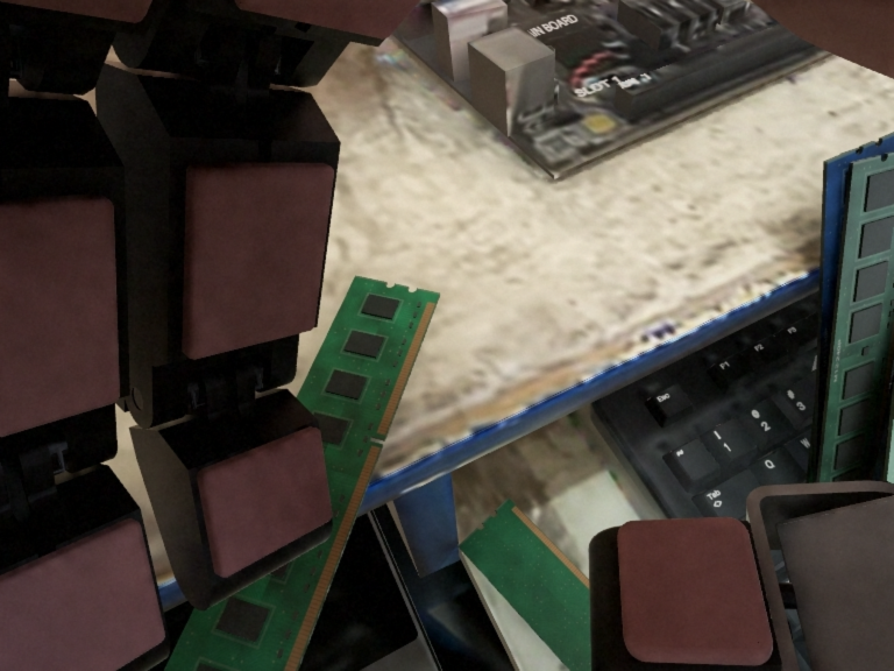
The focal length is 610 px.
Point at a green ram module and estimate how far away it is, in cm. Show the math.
Pixel: (523, 545)
Edge pixels: (517, 612), (572, 563)
Size in pixels = √((572 - 517)² + (612 - 563)²) = 74 px
Real size ≈ 3.0 cm
Depth = focal length · real size / size in pixels = 610 · 3.0 / 74 = 24.7 cm
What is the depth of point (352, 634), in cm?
23.9
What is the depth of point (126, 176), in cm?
8.7
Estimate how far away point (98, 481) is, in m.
0.094
